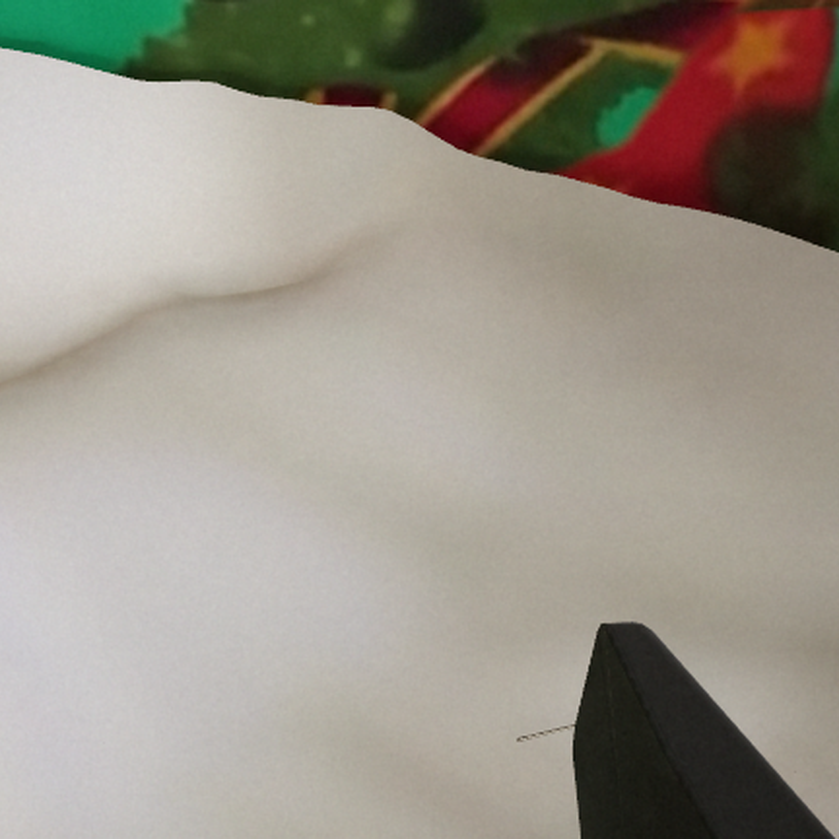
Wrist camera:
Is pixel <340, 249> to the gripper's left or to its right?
Right

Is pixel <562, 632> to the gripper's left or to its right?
Right

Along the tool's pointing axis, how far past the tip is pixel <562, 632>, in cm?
12.3 cm

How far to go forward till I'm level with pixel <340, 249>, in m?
0.124 m

